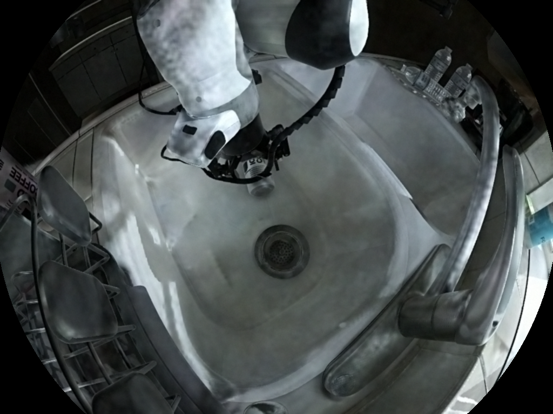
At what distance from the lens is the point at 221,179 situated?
35.6cm

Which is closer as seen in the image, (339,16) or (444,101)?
(339,16)

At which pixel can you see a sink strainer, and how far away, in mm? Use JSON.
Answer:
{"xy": [280, 255], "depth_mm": 406}

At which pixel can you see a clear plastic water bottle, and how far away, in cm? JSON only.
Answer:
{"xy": [441, 92], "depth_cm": 38.8}

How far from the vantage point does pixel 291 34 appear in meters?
0.115

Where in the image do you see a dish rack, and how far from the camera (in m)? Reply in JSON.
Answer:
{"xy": [82, 298], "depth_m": 0.052}

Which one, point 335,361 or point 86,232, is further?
point 335,361

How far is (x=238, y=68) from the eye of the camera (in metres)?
0.150

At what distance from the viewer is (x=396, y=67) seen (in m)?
0.480

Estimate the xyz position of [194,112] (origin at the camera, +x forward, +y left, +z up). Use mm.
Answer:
(176, 86, 100)

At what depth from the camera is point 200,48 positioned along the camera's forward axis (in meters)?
0.107

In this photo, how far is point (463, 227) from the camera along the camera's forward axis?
0.394ft

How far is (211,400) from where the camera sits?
0.325 ft

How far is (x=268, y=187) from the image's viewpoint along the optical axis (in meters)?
0.391

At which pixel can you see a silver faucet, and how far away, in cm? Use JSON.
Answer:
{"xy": [419, 320], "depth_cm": 12.3}

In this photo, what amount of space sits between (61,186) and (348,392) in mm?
281

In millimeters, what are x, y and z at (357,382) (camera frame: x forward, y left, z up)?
(123, -80, -173)

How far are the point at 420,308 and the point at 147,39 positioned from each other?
0.334 metres

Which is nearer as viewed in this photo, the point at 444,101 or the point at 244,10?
the point at 244,10

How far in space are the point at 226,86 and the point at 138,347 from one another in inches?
9.64

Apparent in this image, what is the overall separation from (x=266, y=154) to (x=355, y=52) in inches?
8.33
